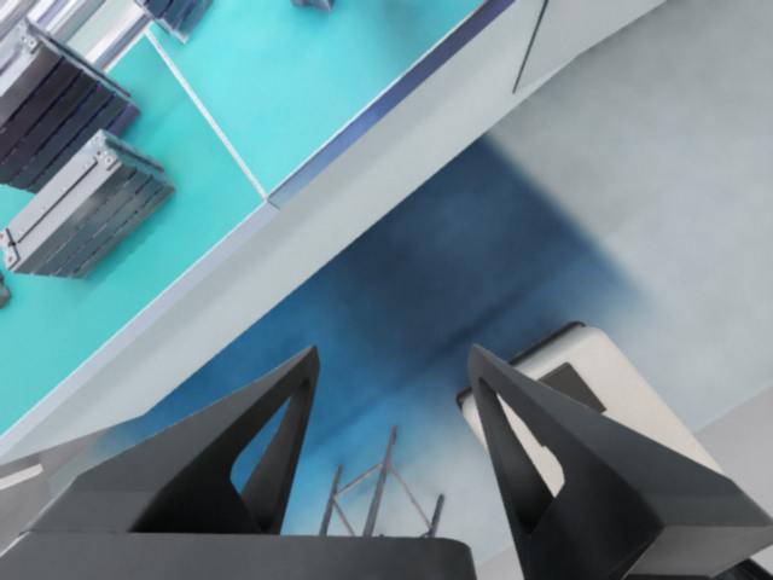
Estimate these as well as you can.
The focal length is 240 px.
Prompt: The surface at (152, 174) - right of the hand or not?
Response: No

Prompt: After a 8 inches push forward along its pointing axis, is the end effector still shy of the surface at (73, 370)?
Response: No

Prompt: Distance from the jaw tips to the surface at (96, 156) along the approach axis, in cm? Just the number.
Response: 17.5

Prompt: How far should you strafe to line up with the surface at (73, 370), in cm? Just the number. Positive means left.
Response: 37.5

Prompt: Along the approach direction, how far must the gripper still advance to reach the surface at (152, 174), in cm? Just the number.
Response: 19.0

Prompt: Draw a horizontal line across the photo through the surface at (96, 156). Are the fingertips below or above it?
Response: Below

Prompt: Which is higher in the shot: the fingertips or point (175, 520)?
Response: The fingertips

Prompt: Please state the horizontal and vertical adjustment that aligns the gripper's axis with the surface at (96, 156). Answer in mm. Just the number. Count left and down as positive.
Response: 293, -90

